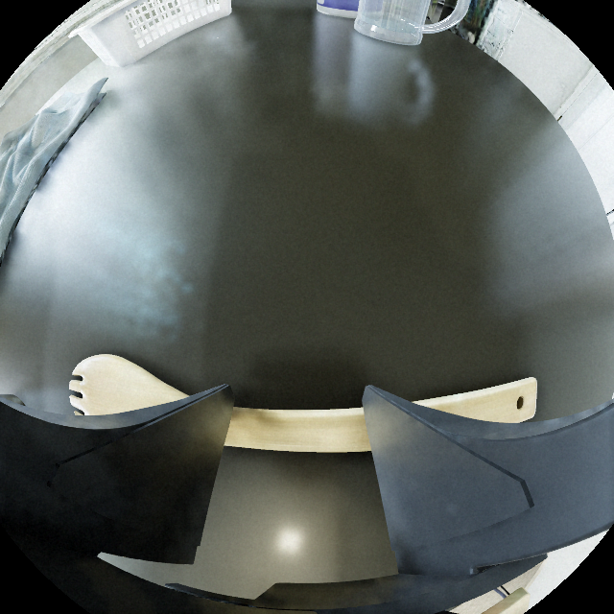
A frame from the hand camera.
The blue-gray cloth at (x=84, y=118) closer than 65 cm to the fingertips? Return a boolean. True
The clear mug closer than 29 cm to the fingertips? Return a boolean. False
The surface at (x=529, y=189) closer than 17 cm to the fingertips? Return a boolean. False
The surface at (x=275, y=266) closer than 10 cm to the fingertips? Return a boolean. True
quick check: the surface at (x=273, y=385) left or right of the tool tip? Left, as far as I can tell.
